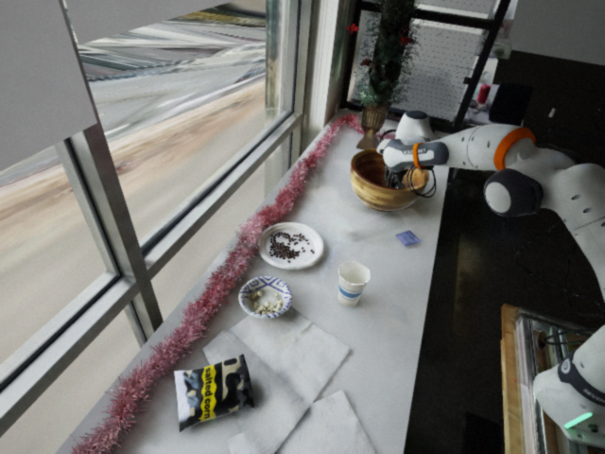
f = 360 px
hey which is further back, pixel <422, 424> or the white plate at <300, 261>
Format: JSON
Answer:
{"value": "pixel <422, 424>"}
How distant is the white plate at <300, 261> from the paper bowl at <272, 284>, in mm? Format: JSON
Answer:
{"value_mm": 141}
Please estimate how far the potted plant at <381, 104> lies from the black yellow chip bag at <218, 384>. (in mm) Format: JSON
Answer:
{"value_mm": 1333}
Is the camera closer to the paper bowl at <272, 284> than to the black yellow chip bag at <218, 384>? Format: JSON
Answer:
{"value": false}
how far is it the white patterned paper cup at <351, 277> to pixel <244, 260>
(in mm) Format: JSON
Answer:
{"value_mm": 323}
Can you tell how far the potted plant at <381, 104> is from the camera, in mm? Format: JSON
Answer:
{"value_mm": 1613}
